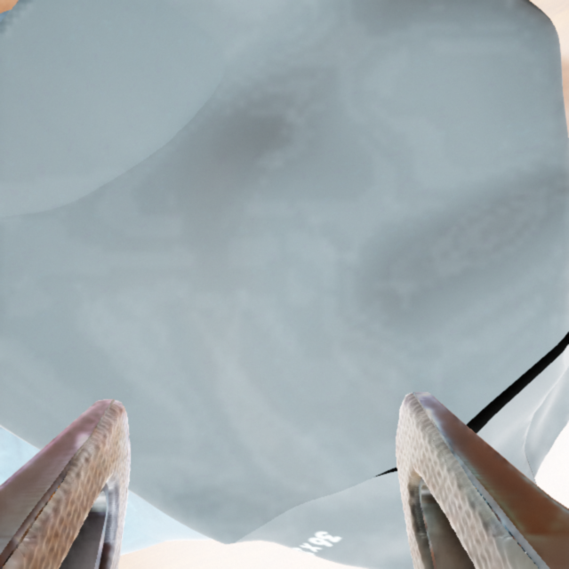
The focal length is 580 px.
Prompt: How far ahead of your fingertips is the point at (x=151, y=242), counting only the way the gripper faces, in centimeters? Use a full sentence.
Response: In the pointing direction, the distance still to close between the jaws and the point at (x=151, y=242) is 9.6 cm.

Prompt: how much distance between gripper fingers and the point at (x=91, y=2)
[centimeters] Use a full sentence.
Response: Right now, the point at (x=91, y=2) is 13.9 cm from the gripper tips.

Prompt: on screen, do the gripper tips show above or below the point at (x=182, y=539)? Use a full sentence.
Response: The gripper tips appear above the point at (x=182, y=539) in the image.

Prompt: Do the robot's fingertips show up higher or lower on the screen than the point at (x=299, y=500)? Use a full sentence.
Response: The robot's fingertips are higher in the camera image.

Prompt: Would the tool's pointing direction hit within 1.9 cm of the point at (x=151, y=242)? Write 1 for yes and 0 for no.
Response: 0

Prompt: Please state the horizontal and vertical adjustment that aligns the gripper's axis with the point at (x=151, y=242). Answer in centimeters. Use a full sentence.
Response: Aligning the claw with the point at (x=151, y=242) in the gripper's frame takes 3.6 cm left and 1.4 cm down.

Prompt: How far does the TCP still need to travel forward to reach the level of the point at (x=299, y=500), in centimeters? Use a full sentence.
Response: Depth-wise, along the approach, the point at (x=299, y=500) lies in front of the fingers by 6.3 cm.

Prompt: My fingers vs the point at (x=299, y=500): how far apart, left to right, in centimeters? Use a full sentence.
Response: Measured sideways from the fingers, the position of the point at (x=299, y=500) is 1.1 cm right.

